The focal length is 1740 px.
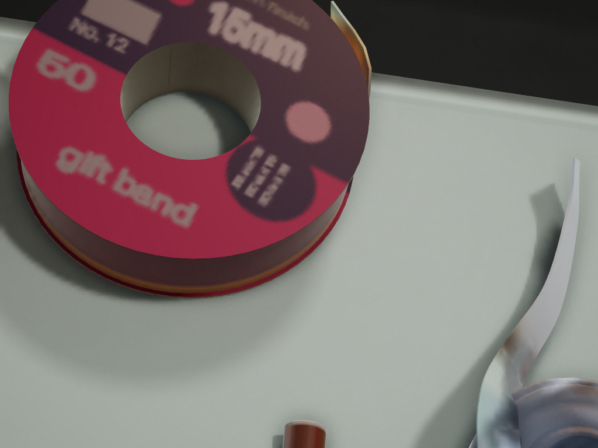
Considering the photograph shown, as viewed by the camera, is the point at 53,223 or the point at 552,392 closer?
the point at 552,392

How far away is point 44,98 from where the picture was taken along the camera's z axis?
443 millimetres

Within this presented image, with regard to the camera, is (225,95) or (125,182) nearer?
(125,182)

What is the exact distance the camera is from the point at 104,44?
17.82 inches

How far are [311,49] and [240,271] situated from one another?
2.50 inches

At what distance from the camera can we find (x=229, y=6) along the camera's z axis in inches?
18.21

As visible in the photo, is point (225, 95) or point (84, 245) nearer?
point (84, 245)

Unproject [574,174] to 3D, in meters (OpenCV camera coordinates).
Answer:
(0.072, -0.013, 0.454)

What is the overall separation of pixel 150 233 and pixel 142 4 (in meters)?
0.069

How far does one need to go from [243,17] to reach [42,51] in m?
0.054

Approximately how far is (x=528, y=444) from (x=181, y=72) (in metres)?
0.138

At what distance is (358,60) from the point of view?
467mm

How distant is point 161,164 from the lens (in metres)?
0.436

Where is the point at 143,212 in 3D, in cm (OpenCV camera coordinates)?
(-3.8, -0.3, 42.9)

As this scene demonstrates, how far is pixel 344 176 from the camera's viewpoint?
440mm

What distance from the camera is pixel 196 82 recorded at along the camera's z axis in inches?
18.57

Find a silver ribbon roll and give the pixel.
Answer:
[507,412]

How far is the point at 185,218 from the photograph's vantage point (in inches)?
16.91
